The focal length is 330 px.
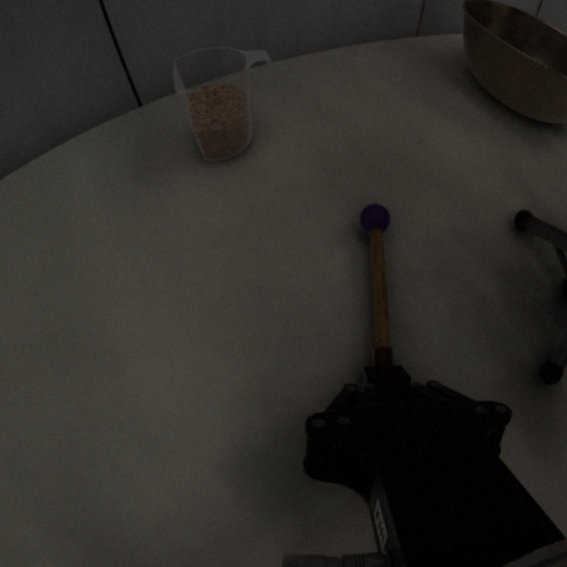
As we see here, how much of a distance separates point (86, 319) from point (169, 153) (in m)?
0.166

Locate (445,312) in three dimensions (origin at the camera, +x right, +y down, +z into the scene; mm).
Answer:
(112, 23, 212)

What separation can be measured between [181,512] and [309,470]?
112 millimetres

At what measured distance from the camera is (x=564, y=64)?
0.276 meters

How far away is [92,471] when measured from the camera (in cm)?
17.7

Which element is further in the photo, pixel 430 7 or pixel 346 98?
pixel 430 7

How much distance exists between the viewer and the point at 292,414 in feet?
0.632

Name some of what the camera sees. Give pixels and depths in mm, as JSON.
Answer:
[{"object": "mallet", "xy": [380, 216], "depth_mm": 211}, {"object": "metal bowl", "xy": [549, 83], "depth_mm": 211}, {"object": "clear grain cup", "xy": [211, 118], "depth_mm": 225}]

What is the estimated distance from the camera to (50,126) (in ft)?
0.930

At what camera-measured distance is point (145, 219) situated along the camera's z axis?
252 mm

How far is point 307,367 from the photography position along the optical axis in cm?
20.4

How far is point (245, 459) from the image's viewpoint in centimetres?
18.3

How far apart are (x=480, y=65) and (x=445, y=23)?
0.190 metres

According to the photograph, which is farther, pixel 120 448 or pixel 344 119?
pixel 344 119

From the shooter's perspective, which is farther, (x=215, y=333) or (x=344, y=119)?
(x=344, y=119)

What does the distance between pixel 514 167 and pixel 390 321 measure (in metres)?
0.217

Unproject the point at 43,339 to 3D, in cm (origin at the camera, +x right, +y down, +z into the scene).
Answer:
(-18.9, 5.0, 21.4)

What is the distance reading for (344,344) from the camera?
0.208m
